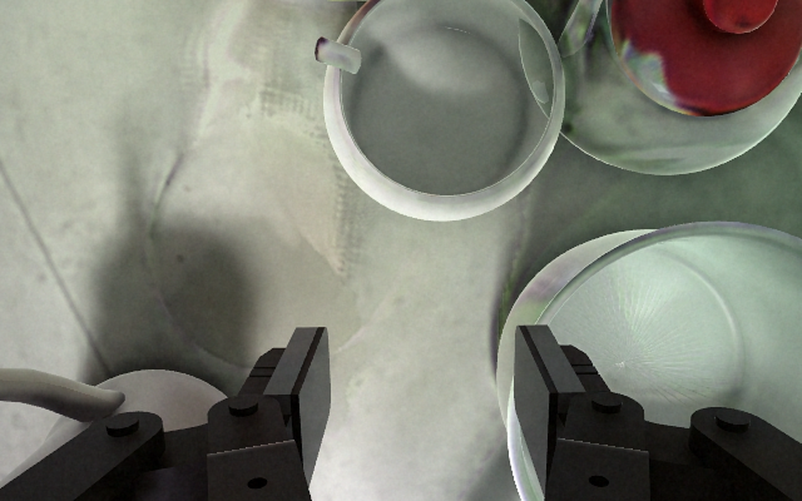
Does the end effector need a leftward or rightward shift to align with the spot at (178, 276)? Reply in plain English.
Left!
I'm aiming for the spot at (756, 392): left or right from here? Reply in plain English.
It's right for the spot at (756, 392).
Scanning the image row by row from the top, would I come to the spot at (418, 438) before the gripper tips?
No.
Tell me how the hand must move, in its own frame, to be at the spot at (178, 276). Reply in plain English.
It's 4.9 inches left, 1.5 inches down and 7.7 inches forward.
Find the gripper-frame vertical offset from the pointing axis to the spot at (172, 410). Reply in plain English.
About 3.4 inches down.
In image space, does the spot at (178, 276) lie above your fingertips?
Yes.
